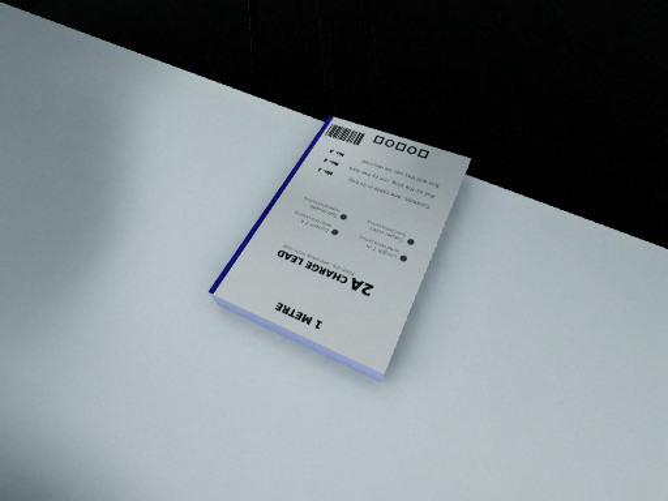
The distance from the camera to the surface at (394,138) is twenty-six centimetres.
The surface at (135,315) has a depth from the camera of twenty-three centimetres.
When the surface at (406,249) and the surface at (283,441) are compared by camera distance, the farther is the surface at (406,249).
From the camera, the surface at (8,50) is more distant than the surface at (205,436) by seventeen centimetres.
The surface at (286,382) lies at roughly twenty centimetres from the camera.
